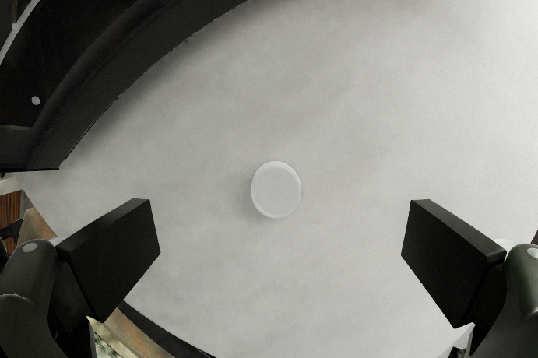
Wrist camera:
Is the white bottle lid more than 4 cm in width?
No

